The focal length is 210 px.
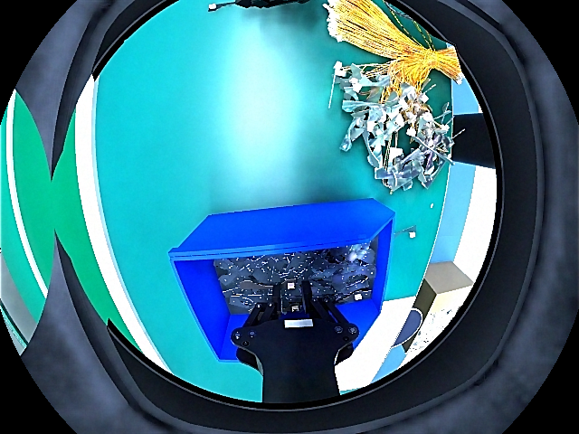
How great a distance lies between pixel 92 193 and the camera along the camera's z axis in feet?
0.623

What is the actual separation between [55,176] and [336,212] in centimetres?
42.9

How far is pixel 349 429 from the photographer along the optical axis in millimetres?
12

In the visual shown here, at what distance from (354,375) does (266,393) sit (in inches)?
15.04

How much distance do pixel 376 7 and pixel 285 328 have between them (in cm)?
32.2

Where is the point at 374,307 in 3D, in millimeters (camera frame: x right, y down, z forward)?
(100, 107, 215)

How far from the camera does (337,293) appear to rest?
0.215 meters

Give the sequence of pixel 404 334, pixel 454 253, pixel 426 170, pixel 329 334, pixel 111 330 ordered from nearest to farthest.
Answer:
pixel 111 330 → pixel 329 334 → pixel 426 170 → pixel 404 334 → pixel 454 253

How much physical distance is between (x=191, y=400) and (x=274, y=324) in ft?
0.464

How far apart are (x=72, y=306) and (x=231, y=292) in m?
0.225

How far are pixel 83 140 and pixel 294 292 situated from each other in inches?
13.12

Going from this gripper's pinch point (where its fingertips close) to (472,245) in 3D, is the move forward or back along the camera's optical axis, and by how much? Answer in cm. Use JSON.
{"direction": "forward", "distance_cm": 103.7}

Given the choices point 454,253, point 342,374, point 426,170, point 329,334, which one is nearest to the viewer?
point 329,334

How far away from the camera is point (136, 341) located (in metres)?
0.282

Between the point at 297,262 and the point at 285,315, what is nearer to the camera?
the point at 297,262

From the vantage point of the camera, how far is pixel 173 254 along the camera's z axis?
0.417 feet

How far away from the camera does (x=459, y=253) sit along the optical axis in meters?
1.246

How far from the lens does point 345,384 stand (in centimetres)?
35.3

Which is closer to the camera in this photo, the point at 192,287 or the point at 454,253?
the point at 192,287

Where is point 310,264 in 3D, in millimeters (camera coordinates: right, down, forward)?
(21, 46, 200)

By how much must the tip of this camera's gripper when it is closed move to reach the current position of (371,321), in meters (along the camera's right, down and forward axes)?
(0.088, 0.044, 0.000)

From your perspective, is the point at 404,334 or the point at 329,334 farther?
the point at 404,334

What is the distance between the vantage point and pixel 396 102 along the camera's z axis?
144 millimetres

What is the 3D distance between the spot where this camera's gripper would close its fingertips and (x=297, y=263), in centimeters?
2.6

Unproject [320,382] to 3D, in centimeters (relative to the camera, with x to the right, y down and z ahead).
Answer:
(1.7, 9.3, 9.1)

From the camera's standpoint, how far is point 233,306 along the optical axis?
0.739 ft

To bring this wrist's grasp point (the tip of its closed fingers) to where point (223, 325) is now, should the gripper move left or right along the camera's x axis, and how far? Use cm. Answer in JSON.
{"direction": "left", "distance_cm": 7.3}
